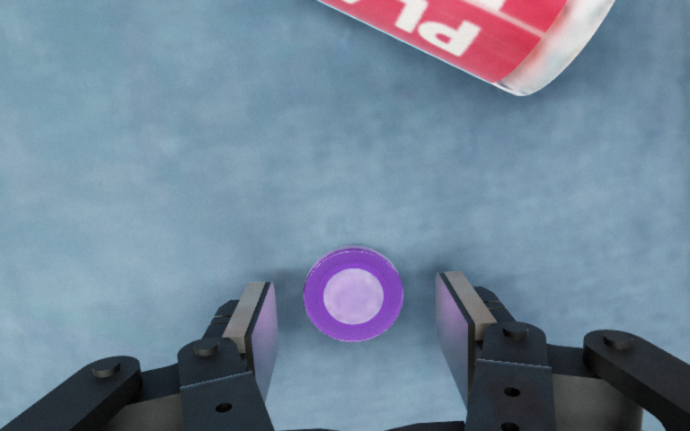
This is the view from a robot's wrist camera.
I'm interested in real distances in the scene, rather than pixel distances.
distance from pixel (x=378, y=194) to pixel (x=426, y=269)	0.03 m
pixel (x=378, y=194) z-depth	0.16 m
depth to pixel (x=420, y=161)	0.16 m
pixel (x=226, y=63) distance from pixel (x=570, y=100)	0.10 m
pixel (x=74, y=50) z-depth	0.15 m
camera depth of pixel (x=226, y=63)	0.15 m
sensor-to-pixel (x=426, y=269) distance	0.16 m
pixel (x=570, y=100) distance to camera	0.15 m
